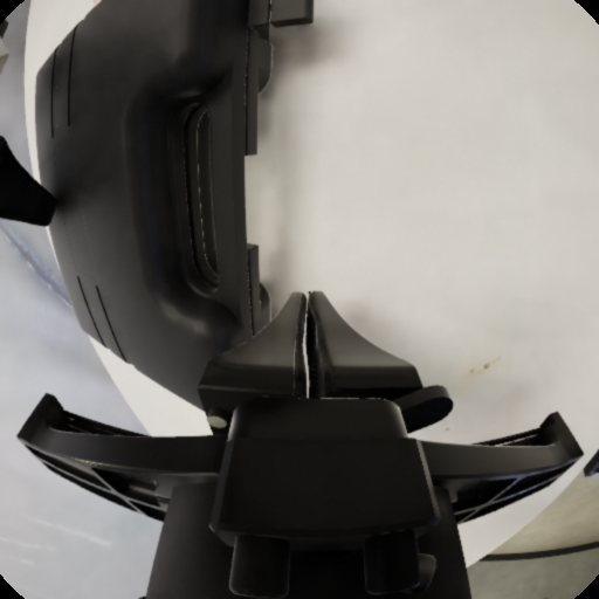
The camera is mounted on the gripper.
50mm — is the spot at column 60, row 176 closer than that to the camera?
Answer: no
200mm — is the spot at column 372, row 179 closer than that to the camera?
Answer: yes
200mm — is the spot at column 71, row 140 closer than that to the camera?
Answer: yes
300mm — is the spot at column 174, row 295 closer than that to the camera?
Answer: yes
